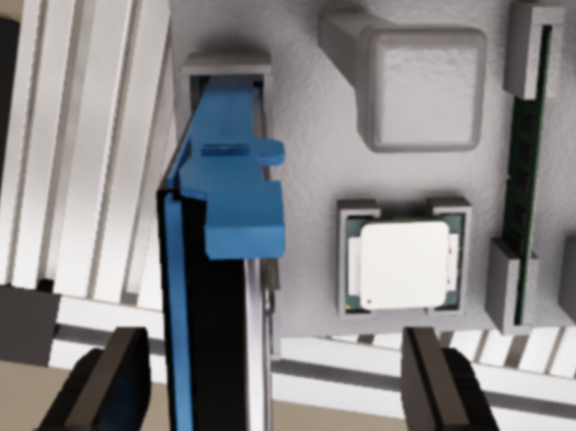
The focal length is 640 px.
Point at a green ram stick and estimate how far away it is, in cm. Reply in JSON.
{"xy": [516, 201], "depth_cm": 29.2}
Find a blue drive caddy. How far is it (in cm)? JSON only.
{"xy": [225, 365], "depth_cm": 14.5}
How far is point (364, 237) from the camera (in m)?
0.285
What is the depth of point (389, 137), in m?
0.148
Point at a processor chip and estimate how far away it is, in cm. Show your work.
Location: (427, 275)
Endpoints: (345, 264), (458, 260)
Apparent size = sqrt((458 - 345)^2 + (264 - 260)^2) = 113 px
Physical size ≈ 5.2 cm
Distance = focal length * physical size / apparent size = 640 * 5.2 / 113 = 29.5 cm
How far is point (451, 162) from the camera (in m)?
0.297
